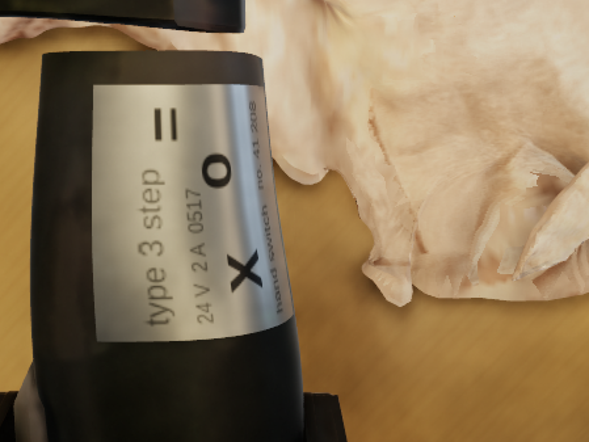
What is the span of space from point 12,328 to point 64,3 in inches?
8.13

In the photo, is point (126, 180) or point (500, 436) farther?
point (500, 436)

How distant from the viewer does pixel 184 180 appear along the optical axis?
0.348ft

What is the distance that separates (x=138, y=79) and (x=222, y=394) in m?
0.05

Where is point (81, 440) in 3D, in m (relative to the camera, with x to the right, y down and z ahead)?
(-0.035, 0.036, 0.109)

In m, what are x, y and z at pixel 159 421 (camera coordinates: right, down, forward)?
(-0.022, 0.032, 0.107)

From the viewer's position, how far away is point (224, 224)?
0.11 m

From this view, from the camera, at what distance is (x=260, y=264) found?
4.34 inches

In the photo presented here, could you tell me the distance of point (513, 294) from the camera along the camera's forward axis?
280 millimetres

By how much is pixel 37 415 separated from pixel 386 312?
19.2 cm

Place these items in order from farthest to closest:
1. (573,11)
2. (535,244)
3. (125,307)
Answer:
(573,11) > (535,244) > (125,307)

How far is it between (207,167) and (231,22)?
0.02 metres

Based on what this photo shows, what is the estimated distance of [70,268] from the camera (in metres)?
0.11

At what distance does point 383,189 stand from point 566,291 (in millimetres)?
84

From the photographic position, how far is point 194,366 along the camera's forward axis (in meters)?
0.11

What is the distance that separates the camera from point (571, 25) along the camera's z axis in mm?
277

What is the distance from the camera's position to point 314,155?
0.27m

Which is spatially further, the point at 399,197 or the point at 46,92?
the point at 399,197

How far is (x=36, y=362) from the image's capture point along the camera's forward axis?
0.11m

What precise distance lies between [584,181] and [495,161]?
0.127ft

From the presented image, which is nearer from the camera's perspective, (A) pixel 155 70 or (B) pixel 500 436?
(A) pixel 155 70

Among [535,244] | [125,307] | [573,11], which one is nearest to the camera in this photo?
[125,307]

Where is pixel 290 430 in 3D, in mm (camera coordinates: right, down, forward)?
(-1, 36, 115)
